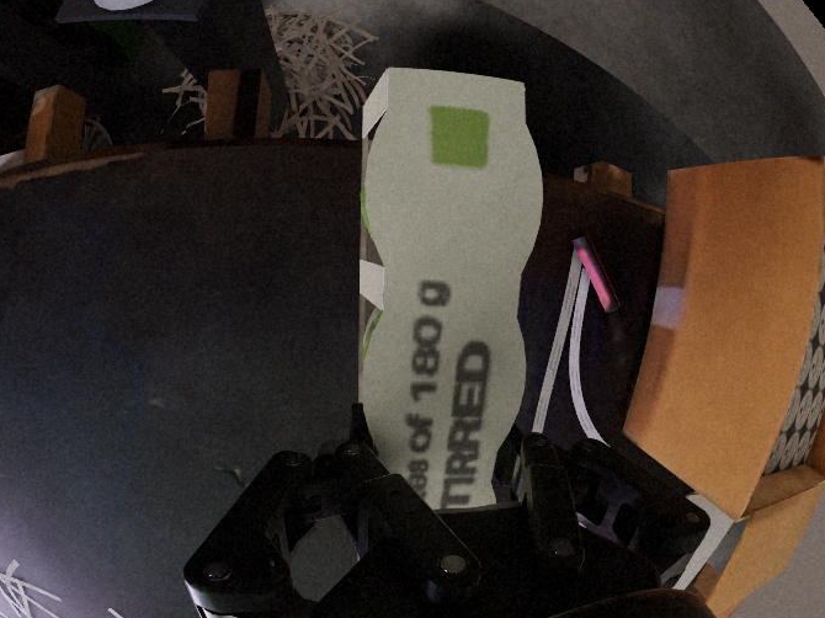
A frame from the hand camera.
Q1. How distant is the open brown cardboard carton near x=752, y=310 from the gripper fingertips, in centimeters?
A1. About 33.2 cm from the open brown cardboard carton near x=752, y=310.

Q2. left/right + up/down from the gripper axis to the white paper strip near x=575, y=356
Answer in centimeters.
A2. The sideways and vertical offset from the gripper's axis to the white paper strip near x=575, y=356 is 20.2 cm to the right and 3.3 cm down.

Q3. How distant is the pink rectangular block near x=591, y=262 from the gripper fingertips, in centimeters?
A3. About 27.9 cm from the pink rectangular block near x=591, y=262.

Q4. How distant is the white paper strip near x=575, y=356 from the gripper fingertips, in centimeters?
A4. About 27.8 cm from the white paper strip near x=575, y=356.

